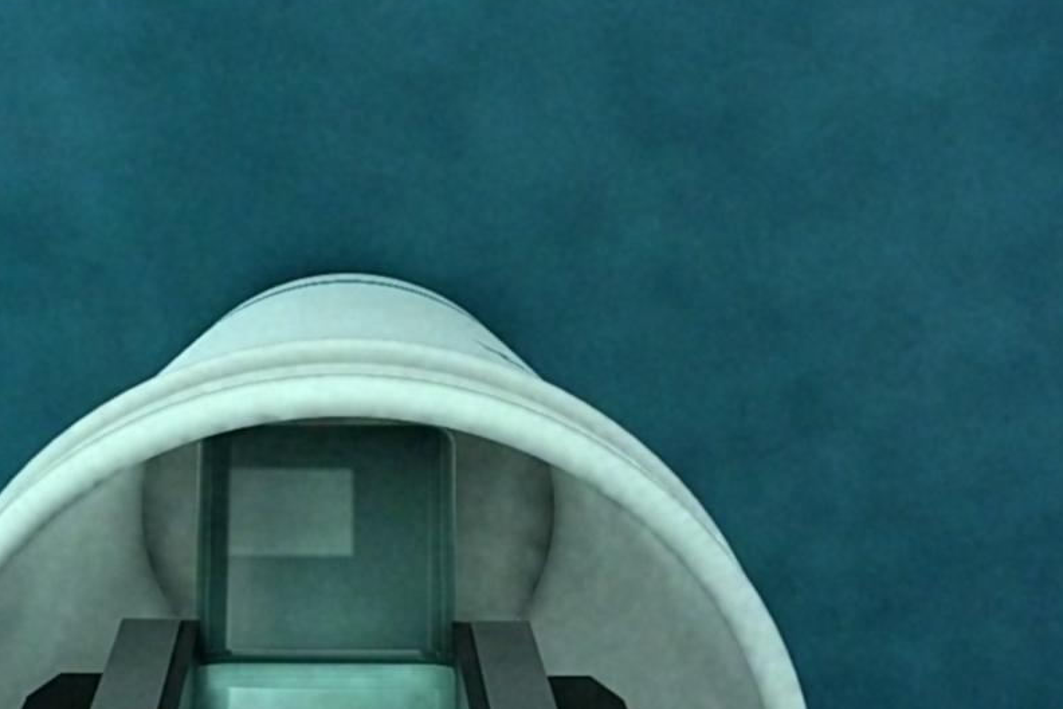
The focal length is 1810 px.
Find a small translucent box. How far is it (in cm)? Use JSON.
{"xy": [282, 578], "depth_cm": 15.3}
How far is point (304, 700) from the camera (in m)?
0.148
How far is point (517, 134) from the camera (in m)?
0.228
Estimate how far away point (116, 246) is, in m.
0.233
